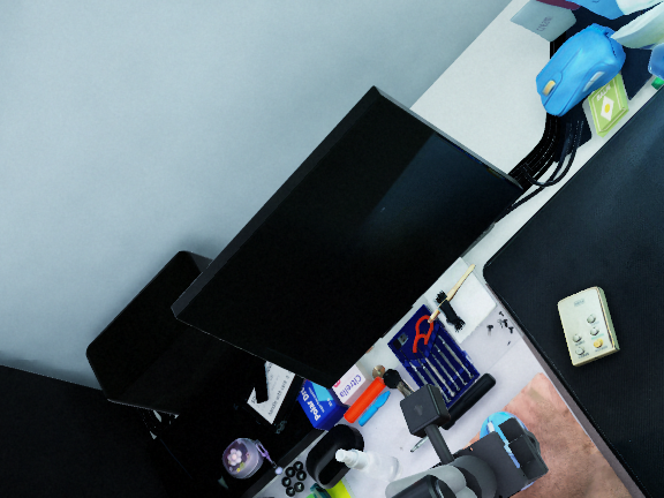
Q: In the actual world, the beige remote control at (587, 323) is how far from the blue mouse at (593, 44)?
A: About 0.3 m apart.
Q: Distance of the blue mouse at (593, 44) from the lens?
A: Roughly 1.8 m from the viewpoint.
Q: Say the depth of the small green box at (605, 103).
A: 1.8 m, roughly.
